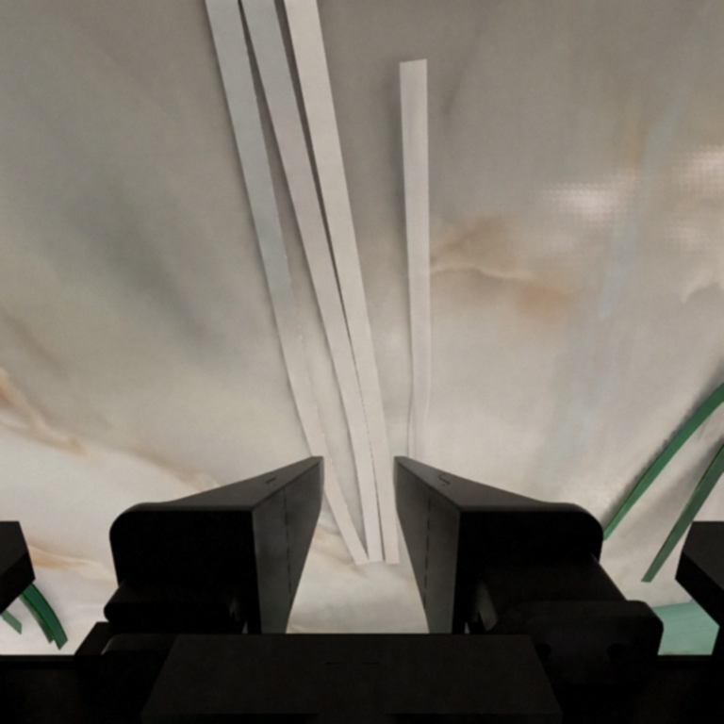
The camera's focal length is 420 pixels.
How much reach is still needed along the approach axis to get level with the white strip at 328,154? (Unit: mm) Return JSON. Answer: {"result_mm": 25}
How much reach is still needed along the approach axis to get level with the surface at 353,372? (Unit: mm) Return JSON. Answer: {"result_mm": 56}
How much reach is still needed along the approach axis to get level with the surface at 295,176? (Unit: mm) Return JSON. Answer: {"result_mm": 27}
